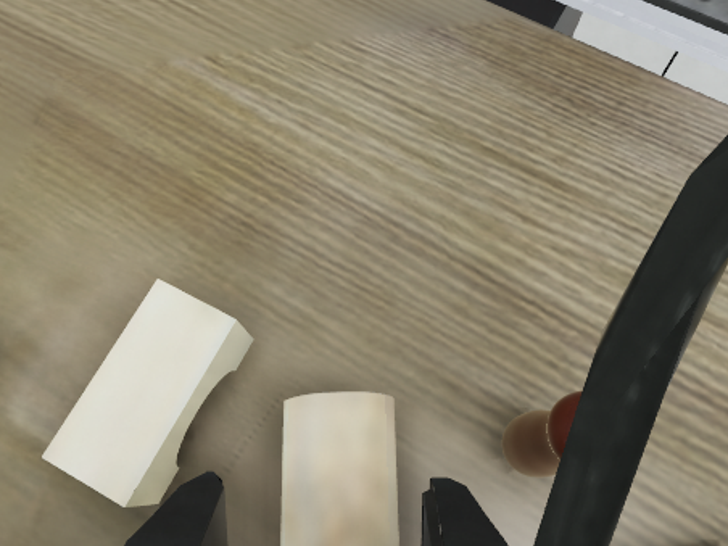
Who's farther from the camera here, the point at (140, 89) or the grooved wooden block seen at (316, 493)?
The more distant is the point at (140, 89).
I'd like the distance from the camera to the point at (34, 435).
That's 21.2 centimeters.
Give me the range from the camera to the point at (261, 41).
Around 25.9 centimeters.
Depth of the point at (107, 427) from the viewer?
About 18.3 centimeters.
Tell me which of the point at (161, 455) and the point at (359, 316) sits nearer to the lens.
The closer one is the point at (161, 455).
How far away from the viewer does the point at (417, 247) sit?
The camera is 22.9 centimeters from the point at (417, 247).
